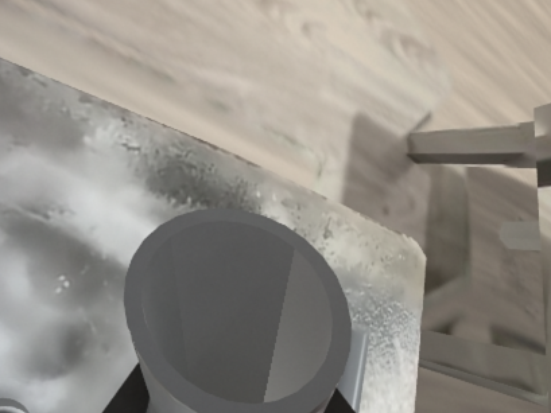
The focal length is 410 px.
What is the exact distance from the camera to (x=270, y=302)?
0.077 metres

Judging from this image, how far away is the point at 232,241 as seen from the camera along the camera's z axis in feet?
0.223

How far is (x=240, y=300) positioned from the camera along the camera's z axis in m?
0.080

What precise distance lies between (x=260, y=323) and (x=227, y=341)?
0.046 ft

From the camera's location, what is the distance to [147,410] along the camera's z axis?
0.076 m

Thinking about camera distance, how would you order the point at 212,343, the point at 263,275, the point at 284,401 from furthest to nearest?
the point at 212,343 > the point at 263,275 > the point at 284,401

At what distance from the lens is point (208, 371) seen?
0.103 metres

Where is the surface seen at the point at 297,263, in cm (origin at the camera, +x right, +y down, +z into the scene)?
(0.3, 0.9, 6.4)

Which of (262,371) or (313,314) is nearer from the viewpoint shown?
(313,314)

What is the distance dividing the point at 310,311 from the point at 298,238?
1.2 centimetres

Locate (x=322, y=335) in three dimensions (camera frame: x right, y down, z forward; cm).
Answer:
(0.7, 1.9, 6.2)

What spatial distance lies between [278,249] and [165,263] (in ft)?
0.059

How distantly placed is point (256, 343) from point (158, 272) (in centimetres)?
3.6

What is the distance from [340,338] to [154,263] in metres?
0.028

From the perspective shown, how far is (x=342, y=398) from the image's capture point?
0.270 feet

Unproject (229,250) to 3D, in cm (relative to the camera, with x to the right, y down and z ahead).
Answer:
(-0.8, 0.8, 7.0)

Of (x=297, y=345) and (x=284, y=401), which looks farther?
(x=297, y=345)

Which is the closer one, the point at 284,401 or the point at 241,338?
the point at 284,401

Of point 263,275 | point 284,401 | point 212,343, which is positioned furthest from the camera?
point 212,343

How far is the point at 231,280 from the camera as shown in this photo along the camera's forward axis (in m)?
0.076

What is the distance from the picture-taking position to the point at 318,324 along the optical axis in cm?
6.4

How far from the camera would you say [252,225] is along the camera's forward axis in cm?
6.4

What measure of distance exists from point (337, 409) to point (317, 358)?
2.1 centimetres
